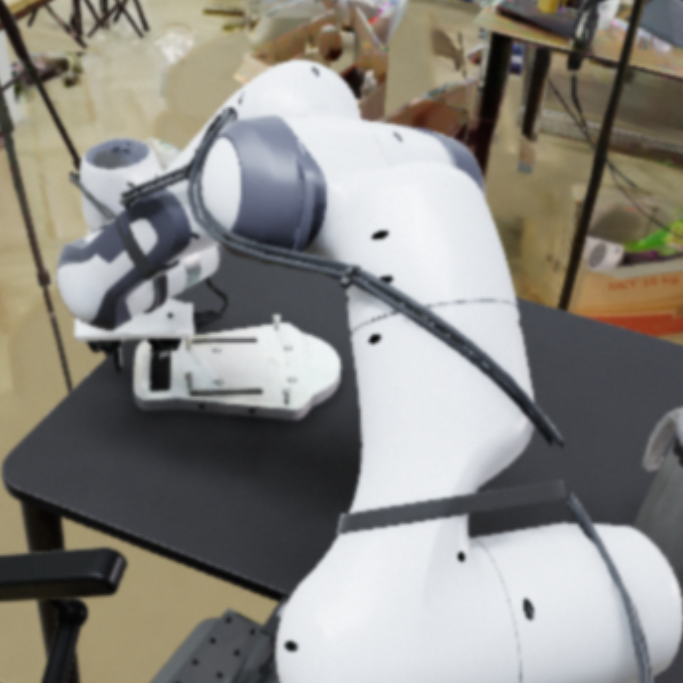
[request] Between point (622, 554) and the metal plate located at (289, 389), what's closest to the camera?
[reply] point (622, 554)
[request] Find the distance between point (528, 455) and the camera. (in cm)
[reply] 126.1
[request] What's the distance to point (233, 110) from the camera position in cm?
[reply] 75.7
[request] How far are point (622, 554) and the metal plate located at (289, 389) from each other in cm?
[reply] 73.4
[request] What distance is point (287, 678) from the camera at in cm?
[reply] 54.6
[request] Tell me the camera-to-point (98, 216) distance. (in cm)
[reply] 106.3
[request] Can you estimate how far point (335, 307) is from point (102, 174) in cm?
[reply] 53.9
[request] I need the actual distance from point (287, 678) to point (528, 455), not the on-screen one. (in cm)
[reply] 76.8
